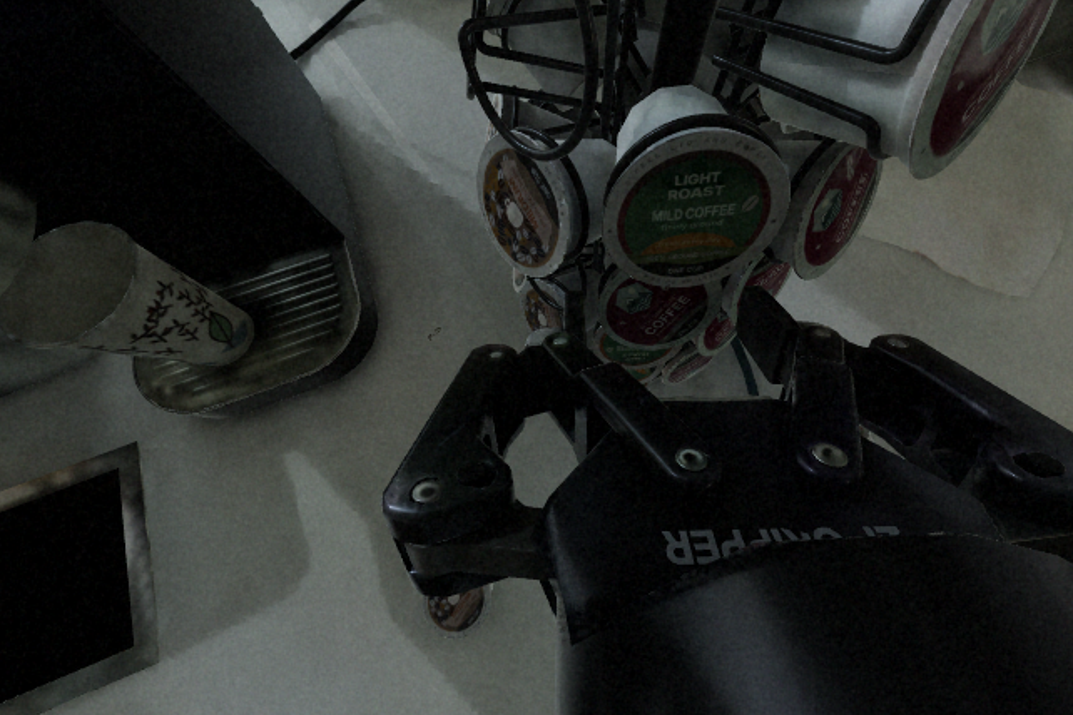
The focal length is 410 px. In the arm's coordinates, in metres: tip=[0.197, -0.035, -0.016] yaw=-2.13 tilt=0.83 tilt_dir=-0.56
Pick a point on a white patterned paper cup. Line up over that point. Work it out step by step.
White patterned paper cup: pixel (104, 311)
Where the gripper would land: (649, 320)
Error right in the image ~ -0.382 m
Error up in the image ~ 0.052 m
Image right, in the arm's axes = (cos(yaw), sin(yaw)) = (cos(-2.13), sin(-2.13)) = (-0.531, -0.848)
Image up, in the arm's axes = (-sin(yaw), cos(yaw)) = (0.848, -0.531)
Move = error right * image right + error up * image up = -0.382 * (-0.531, -0.848) + 0.052 * (0.848, -0.531) = (0.247, 0.296) m
Goal = tip + move = (0.197, -0.035) + (0.247, 0.296) = (0.444, 0.261) m
Length of the move = sqrt(0.247**2 + 0.296**2) = 0.386 m
Lined up before the move (within 0.02 m)? 0.386 >= 0.02, so no
